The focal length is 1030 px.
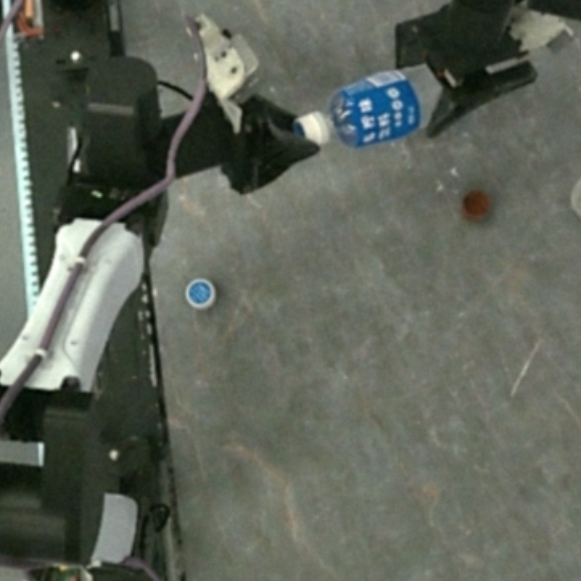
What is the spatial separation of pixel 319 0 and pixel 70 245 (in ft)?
1.752

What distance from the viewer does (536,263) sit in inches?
44.41

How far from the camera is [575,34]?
1.168 m

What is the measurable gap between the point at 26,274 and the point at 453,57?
521mm

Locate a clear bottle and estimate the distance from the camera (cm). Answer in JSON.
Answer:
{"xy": [393, 97], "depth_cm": 98.3}

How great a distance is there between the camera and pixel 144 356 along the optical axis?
3.703 ft

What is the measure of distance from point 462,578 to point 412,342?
0.250m

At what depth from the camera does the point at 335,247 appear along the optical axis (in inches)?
44.87

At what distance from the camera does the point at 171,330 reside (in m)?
1.133

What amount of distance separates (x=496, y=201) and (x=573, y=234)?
9.3cm

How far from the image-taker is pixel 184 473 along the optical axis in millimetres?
1108

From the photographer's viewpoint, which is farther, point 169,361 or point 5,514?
point 169,361

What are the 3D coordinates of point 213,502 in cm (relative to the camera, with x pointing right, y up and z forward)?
(-8.0, -22.1, 110.3)

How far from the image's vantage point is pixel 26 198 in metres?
1.163

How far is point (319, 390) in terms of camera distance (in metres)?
1.116

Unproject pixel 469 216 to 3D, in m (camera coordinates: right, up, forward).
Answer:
(0.196, 0.081, 1.116)
